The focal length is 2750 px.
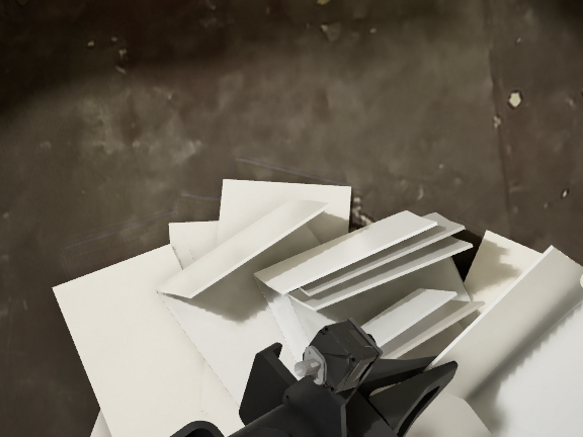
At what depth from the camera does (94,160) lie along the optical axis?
1.75 meters

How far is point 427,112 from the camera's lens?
1.72 meters

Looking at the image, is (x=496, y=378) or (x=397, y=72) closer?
(x=496, y=378)

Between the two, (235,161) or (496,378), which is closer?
(496,378)

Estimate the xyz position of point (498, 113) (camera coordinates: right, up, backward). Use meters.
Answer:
(0.129, 0.065, -1.716)

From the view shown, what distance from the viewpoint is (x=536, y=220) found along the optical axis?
1.69 metres

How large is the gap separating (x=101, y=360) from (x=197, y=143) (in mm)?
161

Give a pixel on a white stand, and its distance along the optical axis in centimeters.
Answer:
(326, 261), 162.9 centimeters

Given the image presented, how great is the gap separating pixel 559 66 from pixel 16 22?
0.35 meters

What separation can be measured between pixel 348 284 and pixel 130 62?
0.24m

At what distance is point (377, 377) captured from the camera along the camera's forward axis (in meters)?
1.43

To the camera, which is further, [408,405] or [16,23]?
[16,23]

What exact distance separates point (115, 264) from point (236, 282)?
0.08 meters

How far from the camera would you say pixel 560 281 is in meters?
1.49

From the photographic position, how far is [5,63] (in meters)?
1.78

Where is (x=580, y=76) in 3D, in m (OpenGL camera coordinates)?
(0.180, 0.089, -1.715)

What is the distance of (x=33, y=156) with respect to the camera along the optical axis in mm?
1756

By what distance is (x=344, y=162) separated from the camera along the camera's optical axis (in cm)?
172.2
